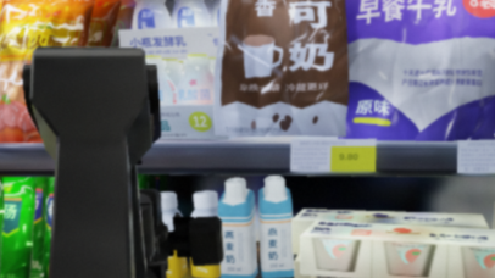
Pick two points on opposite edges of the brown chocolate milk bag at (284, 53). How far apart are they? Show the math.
Actual size: about 14.2 cm
Opposite edges: (217, 53), (347, 53)
Apparent size = 347 - 217 = 130 px
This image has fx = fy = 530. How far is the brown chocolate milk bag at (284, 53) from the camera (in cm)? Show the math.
Distance = focal length * actual size / apparent size = 530 * 14.2 / 130 = 57.9 cm
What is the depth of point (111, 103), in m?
0.326
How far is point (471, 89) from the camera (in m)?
0.547
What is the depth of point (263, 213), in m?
0.790
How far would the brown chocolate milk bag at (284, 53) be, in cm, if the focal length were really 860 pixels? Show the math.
Distance = focal length * actual size / apparent size = 860 * 14.2 / 130 = 93.9 cm
